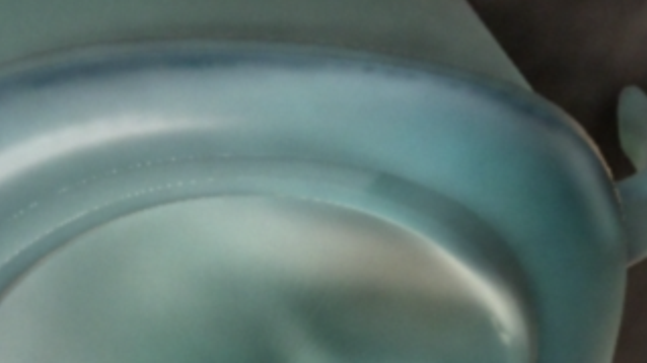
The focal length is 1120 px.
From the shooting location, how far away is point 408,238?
0.176m

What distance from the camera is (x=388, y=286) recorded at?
0.591 feet

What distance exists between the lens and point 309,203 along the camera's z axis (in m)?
0.170

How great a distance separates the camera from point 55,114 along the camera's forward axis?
0.160 meters

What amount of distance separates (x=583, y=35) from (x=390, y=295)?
95 mm

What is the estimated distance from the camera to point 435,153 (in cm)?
16.8

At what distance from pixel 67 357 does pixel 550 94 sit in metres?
0.127

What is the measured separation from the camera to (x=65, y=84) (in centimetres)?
15.8

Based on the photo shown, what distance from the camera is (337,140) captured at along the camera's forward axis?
0.539ft

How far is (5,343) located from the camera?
0.173 metres

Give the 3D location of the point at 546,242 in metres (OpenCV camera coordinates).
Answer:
(0.037, 0.010, 0.181)

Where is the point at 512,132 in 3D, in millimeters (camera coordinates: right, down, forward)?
(29, -7, 169)
